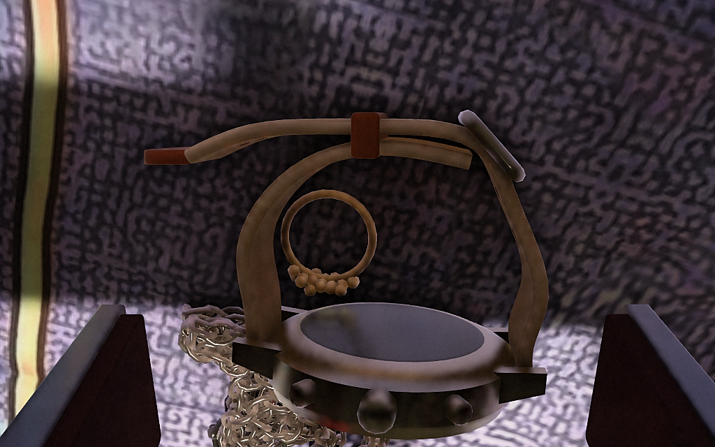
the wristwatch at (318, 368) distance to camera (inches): 4.2
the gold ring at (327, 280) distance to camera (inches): 5.4
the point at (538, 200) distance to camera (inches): 5.1
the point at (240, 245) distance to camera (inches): 4.5
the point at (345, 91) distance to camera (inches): 4.9
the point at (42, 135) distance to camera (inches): 5.3
